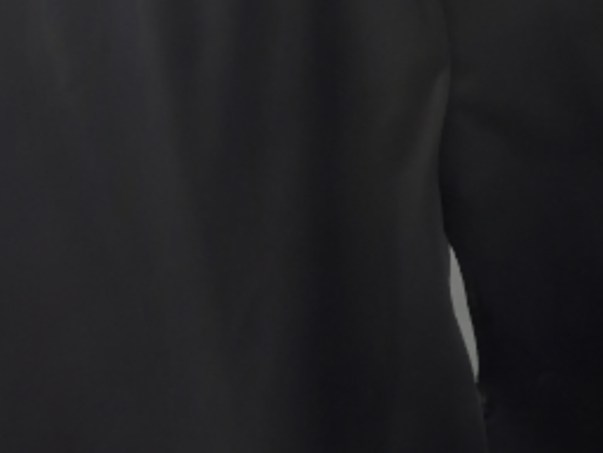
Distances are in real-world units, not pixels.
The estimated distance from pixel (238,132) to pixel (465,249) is 2.0ft.
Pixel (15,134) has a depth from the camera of 3.2ft.
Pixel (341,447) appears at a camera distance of 5.7ft.
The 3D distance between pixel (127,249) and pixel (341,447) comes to 2.1ft.
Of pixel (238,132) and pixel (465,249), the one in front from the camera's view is pixel (238,132).
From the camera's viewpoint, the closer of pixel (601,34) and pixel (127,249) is pixel (127,249).
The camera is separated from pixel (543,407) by 6.9ft.
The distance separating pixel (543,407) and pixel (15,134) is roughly 4.3ft.
